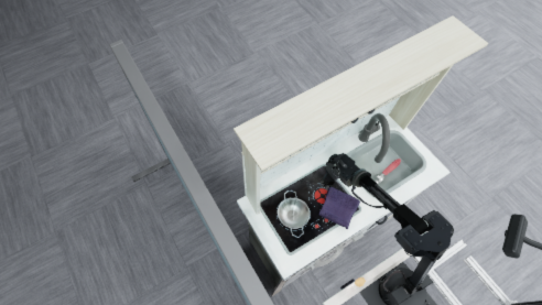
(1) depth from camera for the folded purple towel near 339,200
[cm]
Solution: roughly 108.2 centimeters
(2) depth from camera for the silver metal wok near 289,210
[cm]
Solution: roughly 107.9 centimeters
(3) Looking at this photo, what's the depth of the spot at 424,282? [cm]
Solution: roughly 87.7 centimeters
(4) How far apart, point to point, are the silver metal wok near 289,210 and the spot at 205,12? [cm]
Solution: roughly 185.8 centimeters
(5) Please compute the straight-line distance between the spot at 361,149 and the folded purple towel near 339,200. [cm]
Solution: roughly 22.4 centimeters
